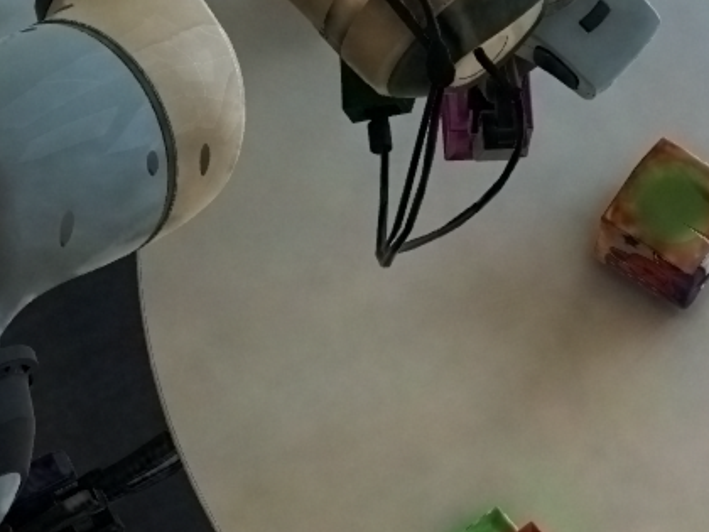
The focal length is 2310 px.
Is the picture cube at 650,223 at less than 0.67 m from the camera?
(A) Yes
(B) No
(B)
Is the spot at pixel 147,149 located more distant from the camera compared to the spot at pixel 498,472?
(A) No
(B) Yes
(A)
Does the spot at pixel 203,330 lie farther from the camera than the spot at pixel 308,16?
(A) No
(B) Yes
(B)
Seen from the camera, which is farther off, the spot at pixel 7,129 or the spot at pixel 652,377?
(A) the spot at pixel 652,377
(B) the spot at pixel 7,129
(A)
Estimate how far from the lens the spot at pixel 640,483 is.
(A) 1.62 m
(B) 1.06 m
(A)
